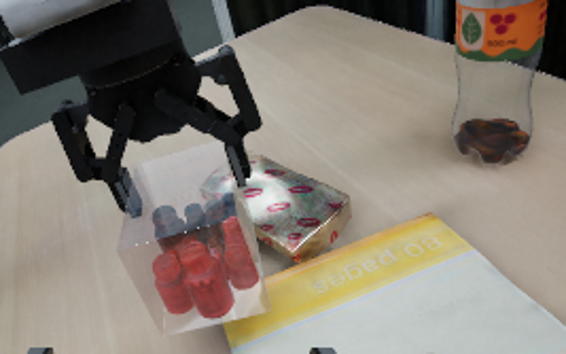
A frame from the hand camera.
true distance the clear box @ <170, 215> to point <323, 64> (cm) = 48.6
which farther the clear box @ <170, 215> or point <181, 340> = point <181, 340>
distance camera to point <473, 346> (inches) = 13.5
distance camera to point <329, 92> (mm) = 643
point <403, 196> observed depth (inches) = 18.5
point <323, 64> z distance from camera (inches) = 27.9
